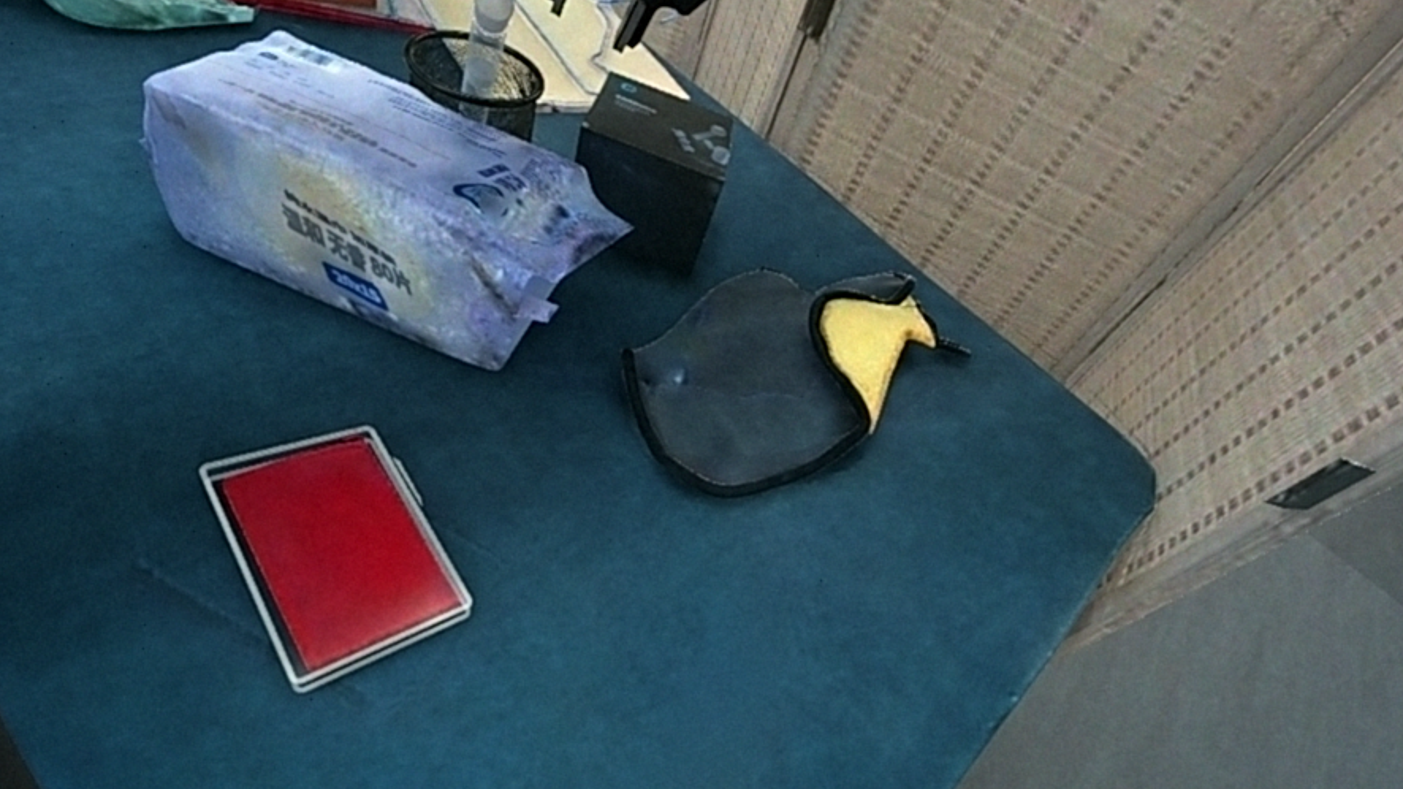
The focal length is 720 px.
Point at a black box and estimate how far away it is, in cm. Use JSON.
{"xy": [678, 167], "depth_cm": 51.9}
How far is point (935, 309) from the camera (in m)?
0.683
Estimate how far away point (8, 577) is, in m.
0.303
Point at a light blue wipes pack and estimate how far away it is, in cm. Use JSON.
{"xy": [376, 181], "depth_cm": 37.5}
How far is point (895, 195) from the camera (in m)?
0.850
